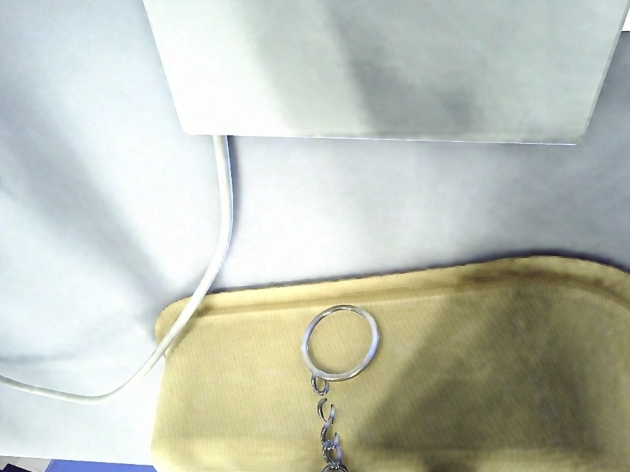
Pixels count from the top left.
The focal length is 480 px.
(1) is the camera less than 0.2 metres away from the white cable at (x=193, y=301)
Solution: Yes
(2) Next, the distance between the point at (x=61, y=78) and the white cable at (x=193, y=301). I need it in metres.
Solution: Approx. 0.080 metres
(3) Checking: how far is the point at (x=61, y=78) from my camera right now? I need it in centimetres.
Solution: Approx. 12.0 centimetres
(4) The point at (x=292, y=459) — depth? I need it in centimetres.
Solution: Approx. 13.9 centimetres
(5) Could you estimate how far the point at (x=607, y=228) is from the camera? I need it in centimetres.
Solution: Approx. 12.6 centimetres
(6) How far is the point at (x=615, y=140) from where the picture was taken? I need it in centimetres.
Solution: Approx. 10.8 centimetres
